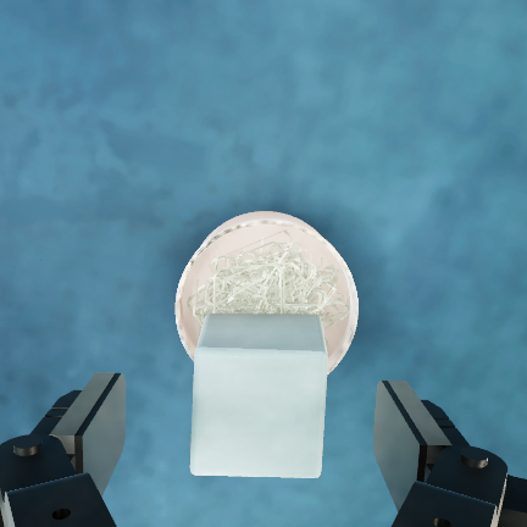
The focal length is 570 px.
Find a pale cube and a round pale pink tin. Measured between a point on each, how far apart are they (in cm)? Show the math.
Pale cube: pixel (268, 362), depth ≈ 15.2 cm
Round pale pink tin: pixel (301, 278), depth ≈ 18.4 cm
Offset in the image plane ≈ 2.4 cm
Depth offset = 18.4 - 15.2 = 3.2 cm
Distance = sqrt(offset in the image plane^2 + depth offset^2) = sqrt(2.4^2 + 3.2^2) = 4.0 cm
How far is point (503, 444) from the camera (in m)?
0.236
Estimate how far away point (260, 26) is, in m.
0.205
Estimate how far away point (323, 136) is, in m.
0.212
